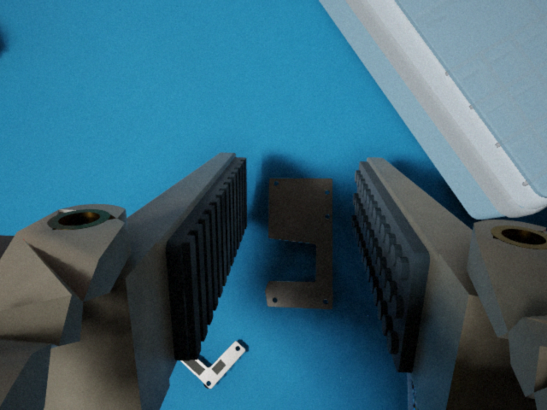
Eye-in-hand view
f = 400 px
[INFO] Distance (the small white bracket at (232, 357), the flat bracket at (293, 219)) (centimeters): 4.3
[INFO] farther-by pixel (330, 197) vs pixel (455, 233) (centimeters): 6.5
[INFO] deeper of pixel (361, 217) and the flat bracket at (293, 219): flat bracket at (293, 219)
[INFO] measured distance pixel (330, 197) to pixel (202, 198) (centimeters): 5.8
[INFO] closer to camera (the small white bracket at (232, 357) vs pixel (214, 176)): pixel (214, 176)
